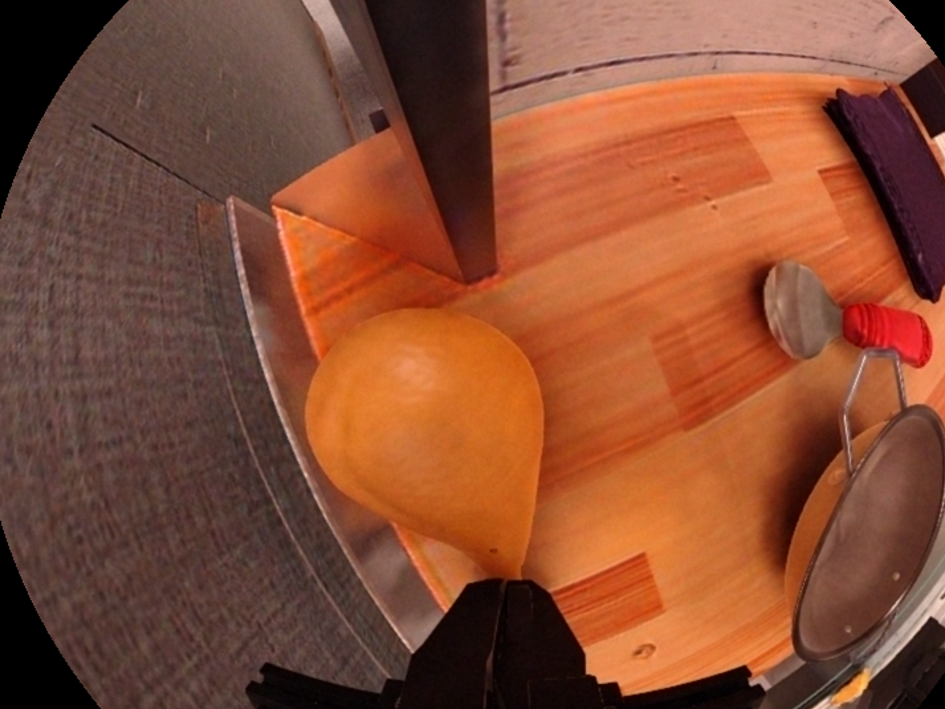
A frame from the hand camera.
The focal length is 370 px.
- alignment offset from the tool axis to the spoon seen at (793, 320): right 9 cm and up 8 cm
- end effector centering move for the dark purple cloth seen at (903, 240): right 18 cm and up 12 cm
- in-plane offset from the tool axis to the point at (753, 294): right 8 cm and up 9 cm
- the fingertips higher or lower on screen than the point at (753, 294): lower
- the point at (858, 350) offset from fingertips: right 14 cm, up 7 cm and forward 1 cm
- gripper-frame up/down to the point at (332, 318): up 8 cm
